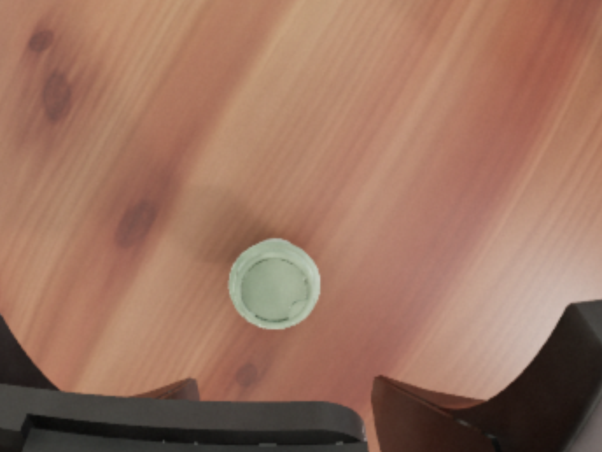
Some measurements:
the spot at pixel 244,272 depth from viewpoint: 0.19 meters
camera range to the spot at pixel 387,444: 0.14 meters
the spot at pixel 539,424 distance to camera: 0.06 meters
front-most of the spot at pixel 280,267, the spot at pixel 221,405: The spot at pixel 221,405
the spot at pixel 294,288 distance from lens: 0.19 meters
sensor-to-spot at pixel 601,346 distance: 0.05 meters
